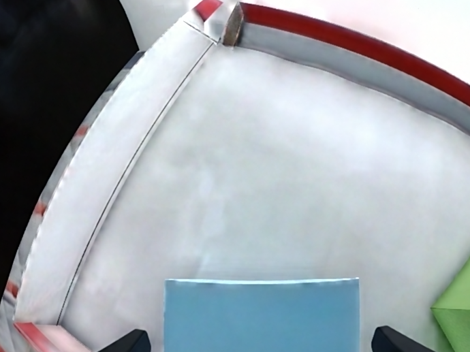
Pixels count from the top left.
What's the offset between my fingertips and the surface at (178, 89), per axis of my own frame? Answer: 5.7 cm left, 10.6 cm up and 11.1 cm forward
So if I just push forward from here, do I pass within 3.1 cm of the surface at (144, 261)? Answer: no
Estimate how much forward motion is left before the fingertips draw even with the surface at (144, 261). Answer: around 5.3 cm
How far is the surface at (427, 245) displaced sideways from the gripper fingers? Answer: 10.2 cm right
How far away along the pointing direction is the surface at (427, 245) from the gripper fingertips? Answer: around 5.5 cm
